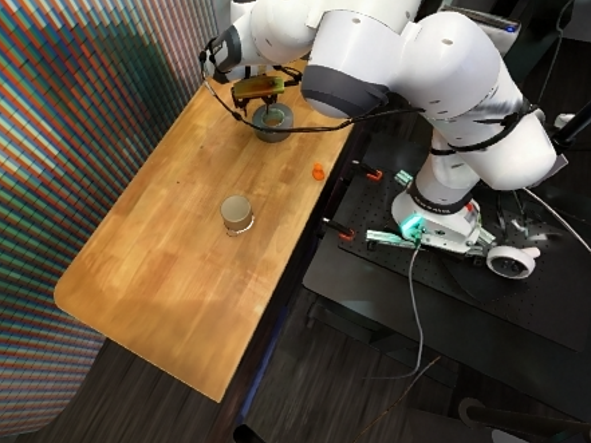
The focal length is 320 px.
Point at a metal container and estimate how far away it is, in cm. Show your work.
Position in the image: (235, 208)
Edges: (230, 195), (242, 231)
Size in pixels = sqrt((242 - 230)**2 + (231 - 195)**2) = 38 px
True size ~ 11.2 cm
Distance = focal length * true size / size in pixels = 320 * 11.2 / 38 = 94.3 cm
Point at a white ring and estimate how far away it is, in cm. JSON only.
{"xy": [504, 261], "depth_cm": 79.8}
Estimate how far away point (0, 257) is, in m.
1.00
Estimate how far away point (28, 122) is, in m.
0.94
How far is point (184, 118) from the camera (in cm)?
118.2
